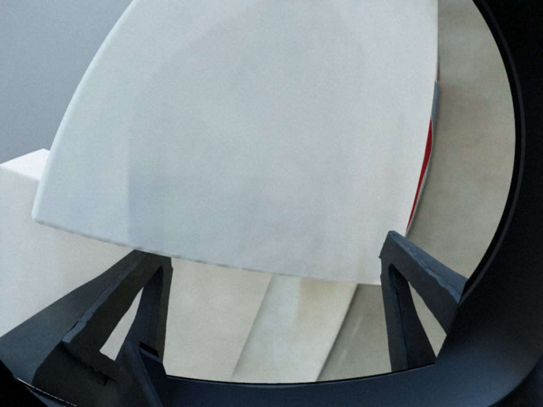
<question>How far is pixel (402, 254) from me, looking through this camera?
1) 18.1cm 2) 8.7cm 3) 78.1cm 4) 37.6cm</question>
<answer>2</answer>
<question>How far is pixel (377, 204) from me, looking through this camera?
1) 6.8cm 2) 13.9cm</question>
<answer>2</answer>
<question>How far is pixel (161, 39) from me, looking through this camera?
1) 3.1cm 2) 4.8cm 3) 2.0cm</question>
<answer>2</answer>
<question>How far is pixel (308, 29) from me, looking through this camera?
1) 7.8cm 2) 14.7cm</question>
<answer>1</answer>
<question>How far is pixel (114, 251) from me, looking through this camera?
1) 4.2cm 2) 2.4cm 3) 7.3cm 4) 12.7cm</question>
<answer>4</answer>
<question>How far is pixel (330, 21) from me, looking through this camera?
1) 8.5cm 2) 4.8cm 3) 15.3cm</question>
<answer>1</answer>
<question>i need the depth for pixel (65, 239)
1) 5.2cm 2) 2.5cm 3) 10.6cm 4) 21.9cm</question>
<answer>3</answer>
